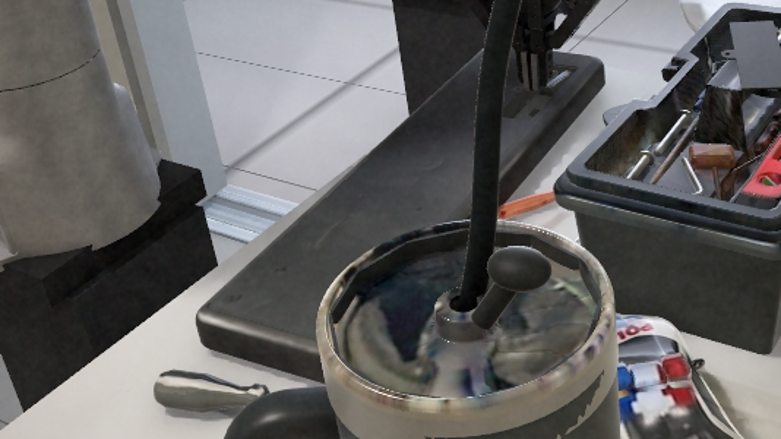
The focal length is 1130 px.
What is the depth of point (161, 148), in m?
2.41
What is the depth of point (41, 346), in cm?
93.1
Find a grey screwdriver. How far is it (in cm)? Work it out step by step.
Position in the image: (180, 384)
Opposite edges: (208, 412), (213, 376)
Size in the image = √((213 − 208)² + (412 − 376)²) = 36 px
Physical size ≈ 2.3 cm
Depth = focal length × physical size / size in the image = 1130 × 2.3 / 36 = 72.2 cm
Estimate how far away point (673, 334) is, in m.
0.68
